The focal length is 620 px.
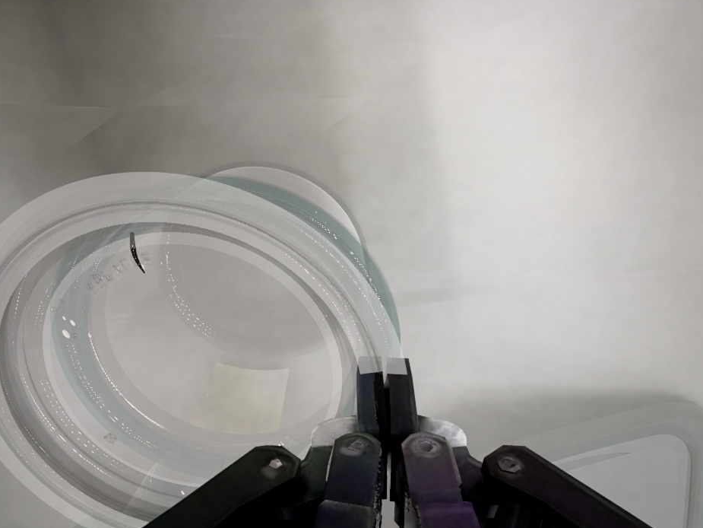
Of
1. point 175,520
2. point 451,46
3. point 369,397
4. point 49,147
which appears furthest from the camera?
point 49,147

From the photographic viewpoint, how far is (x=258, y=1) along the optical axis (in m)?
0.24

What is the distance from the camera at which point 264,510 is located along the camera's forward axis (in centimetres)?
13.0

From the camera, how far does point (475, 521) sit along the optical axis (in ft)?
0.38

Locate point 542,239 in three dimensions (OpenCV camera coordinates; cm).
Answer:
(8.5, -1.1, 27.6)

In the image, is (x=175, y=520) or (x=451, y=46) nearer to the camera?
(x=175, y=520)

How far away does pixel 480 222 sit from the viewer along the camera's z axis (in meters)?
0.27

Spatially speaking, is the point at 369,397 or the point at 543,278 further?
the point at 543,278

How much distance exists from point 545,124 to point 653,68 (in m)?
0.05

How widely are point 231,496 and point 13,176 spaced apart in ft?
0.70

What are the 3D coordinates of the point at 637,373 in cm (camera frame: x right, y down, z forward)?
(13.9, 5.3, 30.0)

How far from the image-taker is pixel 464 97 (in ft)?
0.83

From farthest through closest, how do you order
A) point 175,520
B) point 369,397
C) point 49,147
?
point 49,147 → point 369,397 → point 175,520

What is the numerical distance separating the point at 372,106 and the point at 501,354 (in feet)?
0.44

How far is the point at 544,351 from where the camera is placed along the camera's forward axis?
11.73 inches

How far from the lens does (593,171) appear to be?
0.26 meters

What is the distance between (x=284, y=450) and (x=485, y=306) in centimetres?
16.9

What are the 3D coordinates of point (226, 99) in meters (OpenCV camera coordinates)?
(-0.052, -0.068, 0.259)

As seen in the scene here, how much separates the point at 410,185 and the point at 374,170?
1.7cm

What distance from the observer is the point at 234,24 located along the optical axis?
0.812 ft

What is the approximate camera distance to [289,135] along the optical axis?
0.865 feet

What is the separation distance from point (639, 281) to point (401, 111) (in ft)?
0.44

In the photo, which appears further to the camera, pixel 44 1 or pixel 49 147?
pixel 49 147
